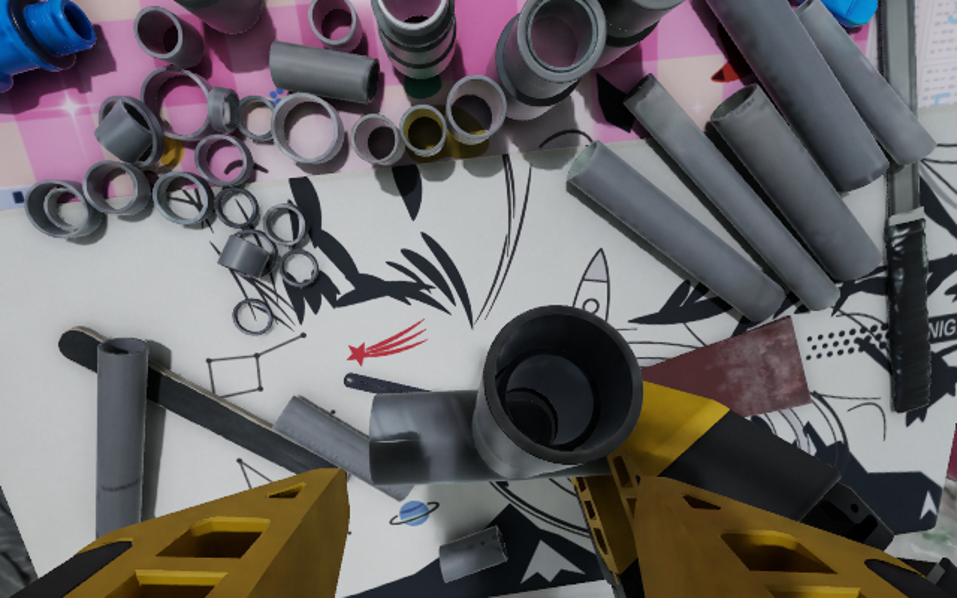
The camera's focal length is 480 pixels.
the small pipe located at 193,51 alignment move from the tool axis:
left by 145 millimeters / up by 85 millimeters
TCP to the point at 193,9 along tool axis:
168 millimeters
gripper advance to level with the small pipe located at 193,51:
186 millimeters
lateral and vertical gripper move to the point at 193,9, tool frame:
left by 131 millimeters / up by 101 millimeters
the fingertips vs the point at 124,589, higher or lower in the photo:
higher
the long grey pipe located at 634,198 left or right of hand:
right
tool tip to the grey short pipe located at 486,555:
246 millimeters
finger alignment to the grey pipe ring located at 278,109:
left by 106 millimeters / up by 59 millimeters
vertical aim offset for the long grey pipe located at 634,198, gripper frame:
up by 17 millimeters
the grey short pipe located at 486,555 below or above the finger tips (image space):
below
